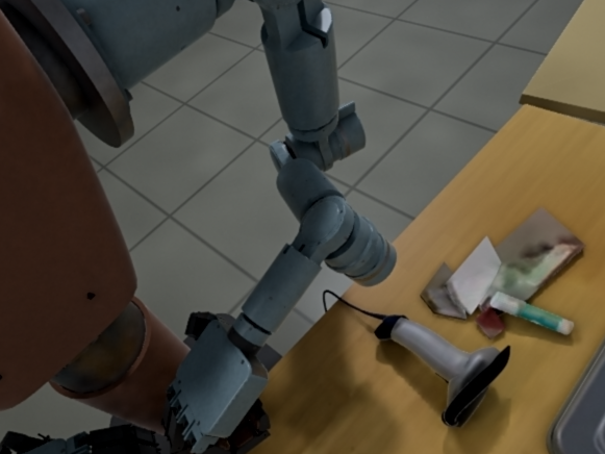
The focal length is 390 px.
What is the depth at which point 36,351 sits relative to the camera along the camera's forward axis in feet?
1.056

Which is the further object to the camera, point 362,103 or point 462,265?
point 362,103

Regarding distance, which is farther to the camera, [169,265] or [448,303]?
[169,265]

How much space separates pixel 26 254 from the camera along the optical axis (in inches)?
11.00

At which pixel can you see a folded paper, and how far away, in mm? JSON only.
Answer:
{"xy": [471, 291], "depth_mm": 600}

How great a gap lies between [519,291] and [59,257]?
594 mm

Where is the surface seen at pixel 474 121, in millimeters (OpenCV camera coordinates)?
(768, -455, 1935)

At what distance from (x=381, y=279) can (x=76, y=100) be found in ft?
1.136

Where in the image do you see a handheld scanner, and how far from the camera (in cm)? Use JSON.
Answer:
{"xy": [460, 404], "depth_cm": 45.6}

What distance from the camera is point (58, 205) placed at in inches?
11.29

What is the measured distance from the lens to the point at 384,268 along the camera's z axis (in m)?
0.448

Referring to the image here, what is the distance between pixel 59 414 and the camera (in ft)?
4.203

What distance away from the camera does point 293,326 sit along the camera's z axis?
139.9cm

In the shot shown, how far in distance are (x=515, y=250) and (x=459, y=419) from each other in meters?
0.291

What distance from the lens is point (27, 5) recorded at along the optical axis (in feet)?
0.881

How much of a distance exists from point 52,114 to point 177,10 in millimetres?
146

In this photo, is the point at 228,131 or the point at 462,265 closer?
the point at 462,265

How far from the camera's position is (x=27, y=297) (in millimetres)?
294

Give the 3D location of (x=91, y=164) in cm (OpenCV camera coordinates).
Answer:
(-17.4, -4.9, 31.8)
